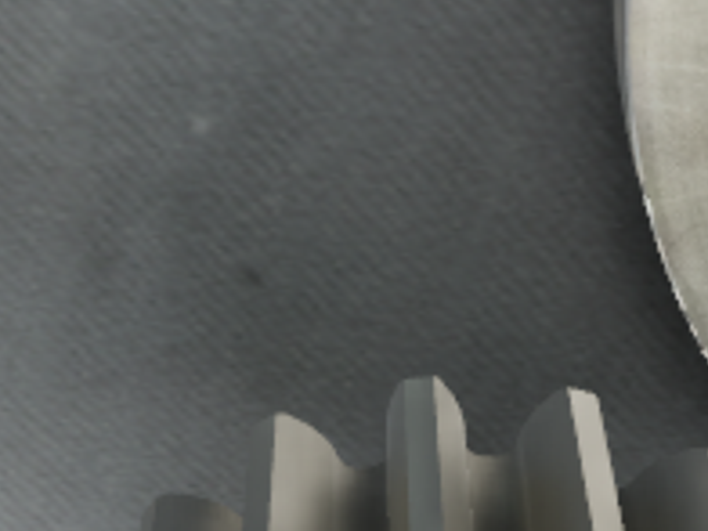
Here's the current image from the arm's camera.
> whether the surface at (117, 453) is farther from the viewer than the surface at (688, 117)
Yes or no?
yes
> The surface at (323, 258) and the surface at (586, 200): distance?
approx. 22mm
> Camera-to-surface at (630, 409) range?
approx. 159mm
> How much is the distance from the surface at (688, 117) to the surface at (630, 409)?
approx. 34mm
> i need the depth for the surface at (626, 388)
approx. 158mm
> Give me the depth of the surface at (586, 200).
approx. 148mm
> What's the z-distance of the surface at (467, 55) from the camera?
approx. 141mm
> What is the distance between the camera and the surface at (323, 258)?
approx. 151mm
